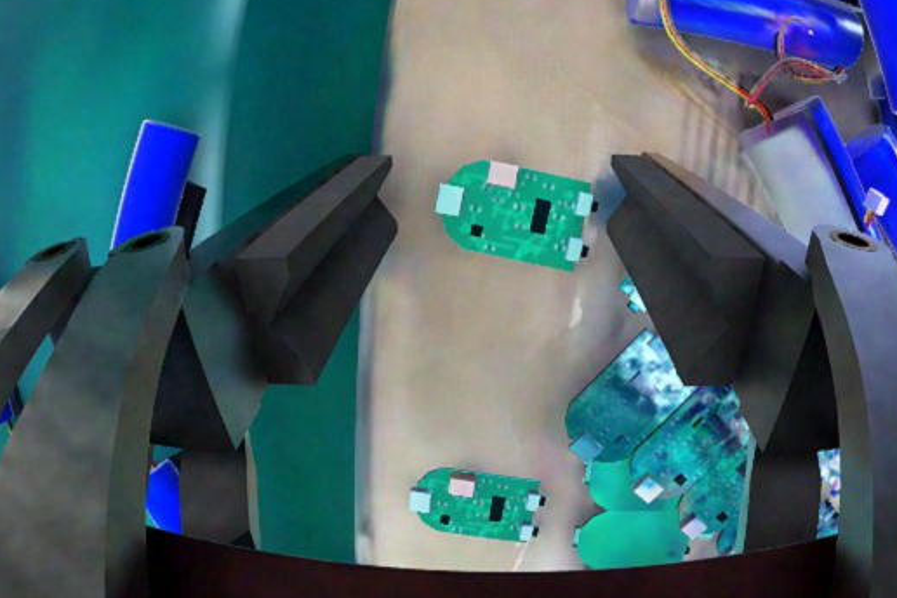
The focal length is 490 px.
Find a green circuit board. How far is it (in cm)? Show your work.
Position in the image: (477, 207)
Edges: (438, 196), (582, 226)
Span in the image = sqrt((582 - 438)**2 + (226 - 196)**2) = 147 px
Actual span ~ 3.8 cm
Distance = focal length * actual span / span in the image = 490 * 3.8 / 147 = 12.7 cm
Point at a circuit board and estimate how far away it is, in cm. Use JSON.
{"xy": [638, 397], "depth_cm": 13.2}
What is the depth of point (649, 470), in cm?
13.3
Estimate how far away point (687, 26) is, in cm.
10.6
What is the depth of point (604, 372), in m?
0.132
